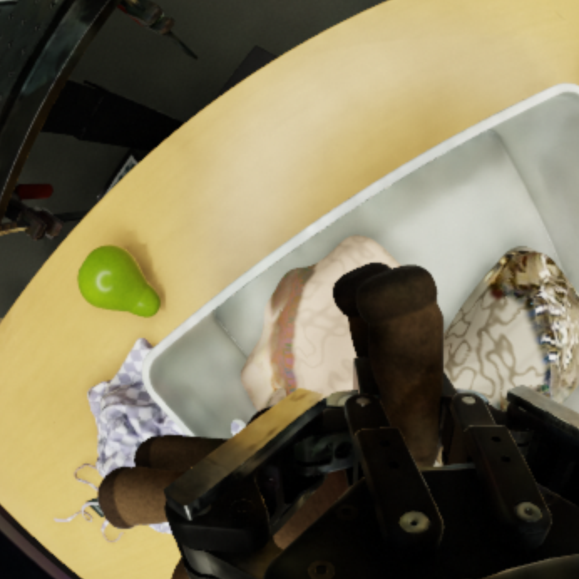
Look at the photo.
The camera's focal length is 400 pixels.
Q: What is the true 3D distance from the spot at (116, 419) to the brown plush moose at (404, 302), in inches? Digits only.
A: 15.3
Q: How far into the scene is the brown plush moose at (404, 302), counting from the camera, in inches? Digits only.
A: 4.6
Q: Is the spot at (116, 419) set back farther from the camera than the spot at (328, 450)?
A: yes
Q: Who's closer to the camera, the spot at (566, 49) or the spot at (151, 571)?
A: spot at (566, 49)
